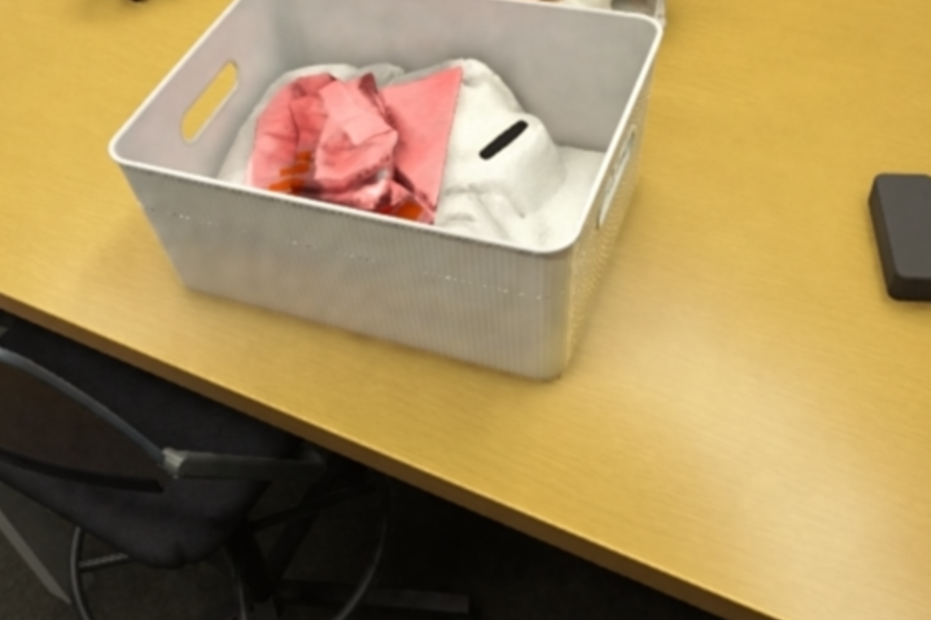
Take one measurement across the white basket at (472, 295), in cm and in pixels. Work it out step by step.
Actual span: about 40.8 cm
Edges: (157, 86), (627, 207)
Apparent span = sqrt((627 - 157)^2 + (207 - 86)^2) = 485 px
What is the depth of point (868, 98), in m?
0.995
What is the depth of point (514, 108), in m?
0.927
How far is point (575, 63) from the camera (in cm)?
89.7
